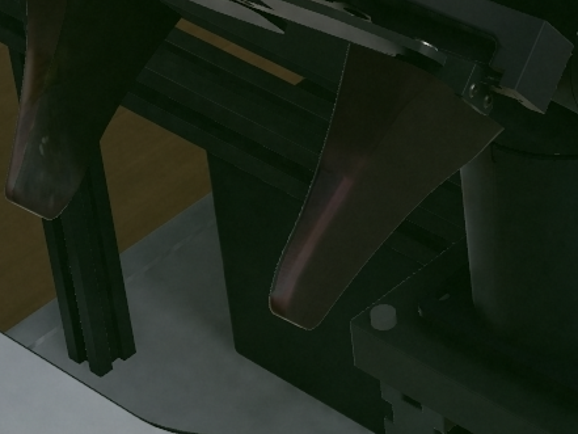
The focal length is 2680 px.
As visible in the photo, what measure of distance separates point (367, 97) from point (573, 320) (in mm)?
225

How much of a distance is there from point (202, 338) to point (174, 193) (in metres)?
0.710

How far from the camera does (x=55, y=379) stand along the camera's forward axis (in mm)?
1007

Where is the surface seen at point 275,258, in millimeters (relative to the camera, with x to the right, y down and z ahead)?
(-7, 24, 1531)

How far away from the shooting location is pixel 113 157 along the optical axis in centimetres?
239.1

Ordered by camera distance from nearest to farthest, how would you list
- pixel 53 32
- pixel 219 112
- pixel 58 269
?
pixel 53 32, pixel 219 112, pixel 58 269

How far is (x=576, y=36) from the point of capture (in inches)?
31.01

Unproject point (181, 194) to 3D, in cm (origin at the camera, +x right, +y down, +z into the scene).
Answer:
(-9.4, -1.9, 233.8)

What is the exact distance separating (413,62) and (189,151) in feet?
5.636

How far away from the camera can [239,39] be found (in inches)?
45.17

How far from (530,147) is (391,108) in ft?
0.571

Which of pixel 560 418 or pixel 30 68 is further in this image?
pixel 560 418

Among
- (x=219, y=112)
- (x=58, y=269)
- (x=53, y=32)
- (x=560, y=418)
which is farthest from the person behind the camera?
(x=58, y=269)

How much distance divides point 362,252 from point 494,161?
160 millimetres

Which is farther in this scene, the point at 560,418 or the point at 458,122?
the point at 560,418

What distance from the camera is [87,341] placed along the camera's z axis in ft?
5.274

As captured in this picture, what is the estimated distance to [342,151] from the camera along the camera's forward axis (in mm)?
666

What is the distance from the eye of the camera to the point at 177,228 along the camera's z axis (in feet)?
5.667

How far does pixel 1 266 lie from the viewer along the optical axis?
89.87 inches

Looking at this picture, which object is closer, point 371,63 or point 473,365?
point 371,63

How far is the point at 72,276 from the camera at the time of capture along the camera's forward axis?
5.177 ft

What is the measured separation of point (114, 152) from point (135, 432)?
56.22 inches

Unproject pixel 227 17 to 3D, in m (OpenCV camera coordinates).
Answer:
(-0.027, -0.086, 1.158)
